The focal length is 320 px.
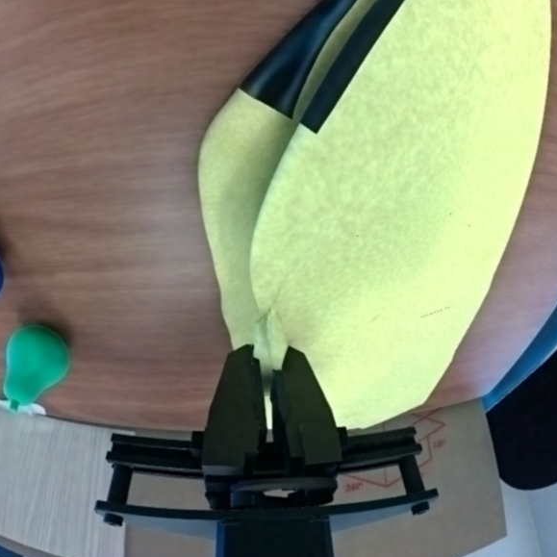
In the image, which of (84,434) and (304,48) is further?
(84,434)

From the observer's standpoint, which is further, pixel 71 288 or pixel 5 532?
pixel 5 532

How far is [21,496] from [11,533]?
0.155ft

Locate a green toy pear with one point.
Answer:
(27, 367)

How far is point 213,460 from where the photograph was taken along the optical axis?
7.7 cm

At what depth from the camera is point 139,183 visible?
0.113 metres

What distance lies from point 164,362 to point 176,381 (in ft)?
0.080

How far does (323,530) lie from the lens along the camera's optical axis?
2.50 inches

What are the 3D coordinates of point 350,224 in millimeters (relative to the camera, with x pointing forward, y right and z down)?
(95, 22, -16)

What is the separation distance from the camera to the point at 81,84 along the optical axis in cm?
8.3

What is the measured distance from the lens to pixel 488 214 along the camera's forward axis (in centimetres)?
11.9

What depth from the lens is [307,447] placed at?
0.082 meters

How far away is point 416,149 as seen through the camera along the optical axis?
0.279ft

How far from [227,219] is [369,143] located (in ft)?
0.216

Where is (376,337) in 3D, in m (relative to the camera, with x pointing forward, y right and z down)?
(0.144, 0.045, 0.027)

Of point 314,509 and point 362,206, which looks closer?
point 314,509

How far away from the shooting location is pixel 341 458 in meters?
0.079

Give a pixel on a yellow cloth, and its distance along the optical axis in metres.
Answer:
(362, 106), 0.072 metres

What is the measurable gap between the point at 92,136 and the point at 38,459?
326mm
